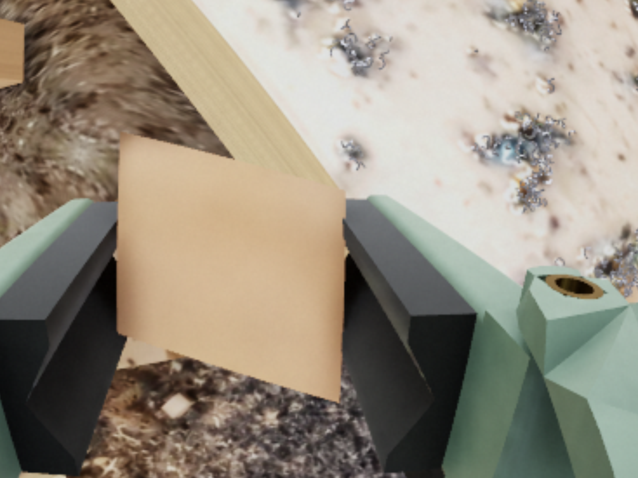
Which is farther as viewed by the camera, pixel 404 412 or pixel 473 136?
pixel 473 136

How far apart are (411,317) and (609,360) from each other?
0.88 inches

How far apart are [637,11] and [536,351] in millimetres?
189

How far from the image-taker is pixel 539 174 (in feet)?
0.518

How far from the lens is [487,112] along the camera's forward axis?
157 millimetres

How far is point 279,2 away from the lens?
14.6 centimetres

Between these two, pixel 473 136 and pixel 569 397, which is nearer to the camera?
pixel 569 397

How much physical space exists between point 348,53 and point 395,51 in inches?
0.62

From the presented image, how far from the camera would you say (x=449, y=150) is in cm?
15.6

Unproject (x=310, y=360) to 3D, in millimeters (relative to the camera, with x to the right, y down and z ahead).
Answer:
(-1, 20, 86)

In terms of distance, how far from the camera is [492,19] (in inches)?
6.14

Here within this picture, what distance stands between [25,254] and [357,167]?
4.16 inches

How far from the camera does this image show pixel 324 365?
0.086m

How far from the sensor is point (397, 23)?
5.96 inches

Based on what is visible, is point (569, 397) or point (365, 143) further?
point (365, 143)

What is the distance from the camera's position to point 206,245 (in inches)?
3.24

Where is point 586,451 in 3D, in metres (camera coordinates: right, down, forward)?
(0.016, 0.012, 0.027)
